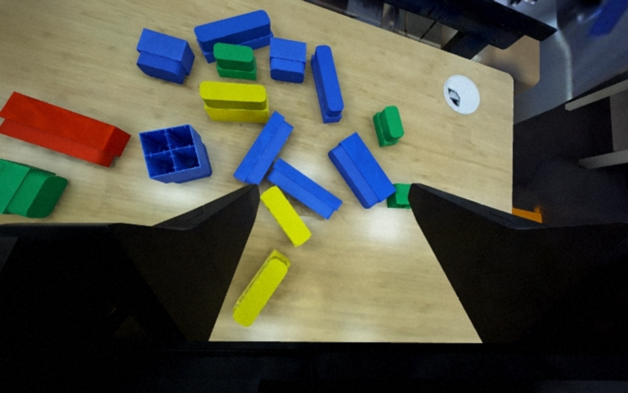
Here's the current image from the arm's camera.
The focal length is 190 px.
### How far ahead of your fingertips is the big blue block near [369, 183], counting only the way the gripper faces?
203 mm.

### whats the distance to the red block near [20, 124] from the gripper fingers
435 mm.

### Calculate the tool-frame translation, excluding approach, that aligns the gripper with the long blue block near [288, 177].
55 mm to the left, 75 mm down.

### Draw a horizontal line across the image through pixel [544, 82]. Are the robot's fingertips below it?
Yes.

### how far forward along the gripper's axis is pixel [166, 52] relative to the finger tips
270 mm.

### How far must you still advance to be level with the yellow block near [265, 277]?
71 mm.

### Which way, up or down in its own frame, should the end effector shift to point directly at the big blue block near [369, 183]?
Down.

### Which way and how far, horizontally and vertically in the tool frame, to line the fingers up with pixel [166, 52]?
243 mm to the left, 96 mm up.

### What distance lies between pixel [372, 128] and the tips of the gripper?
321 mm.

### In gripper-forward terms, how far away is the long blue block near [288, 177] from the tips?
185 mm.

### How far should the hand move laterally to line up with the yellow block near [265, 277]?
78 mm to the left.

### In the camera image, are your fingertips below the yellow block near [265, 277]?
No.

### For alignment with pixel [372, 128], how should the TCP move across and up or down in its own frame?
102 mm to the right, 22 mm down.

